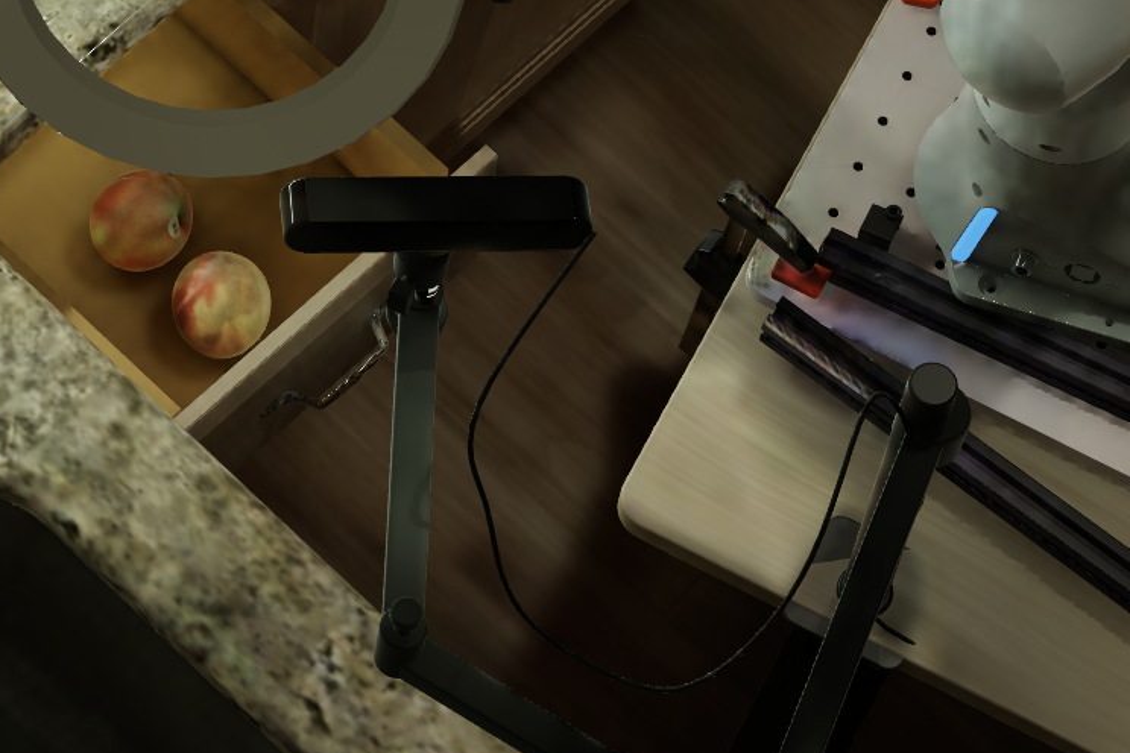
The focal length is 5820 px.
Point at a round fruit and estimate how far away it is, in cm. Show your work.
Pixel: (140, 240)
Opposite edges: (104, 257), (179, 183)
Size in pixels = √((179 − 104)² + (257 − 183)²) = 105 px
Physical size ≈ 6.9 cm
Distance = focal length × physical size ÷ size in pixels = 5820 × 6.9 ÷ 105 = 382.5 cm
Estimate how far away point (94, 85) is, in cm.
201.5
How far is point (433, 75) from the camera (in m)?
4.438
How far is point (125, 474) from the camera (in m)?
3.594
